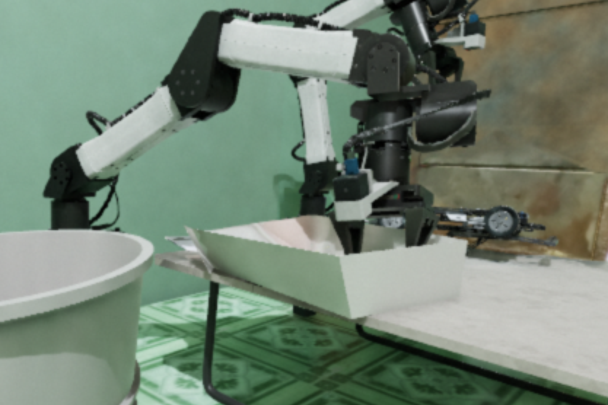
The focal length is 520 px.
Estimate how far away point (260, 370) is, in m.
0.99
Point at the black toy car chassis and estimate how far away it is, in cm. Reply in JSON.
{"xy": [492, 226], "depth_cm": 87.5}
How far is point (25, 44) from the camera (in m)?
1.04
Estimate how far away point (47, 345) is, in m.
0.32
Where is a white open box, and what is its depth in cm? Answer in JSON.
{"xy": [391, 283], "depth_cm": 56.2}
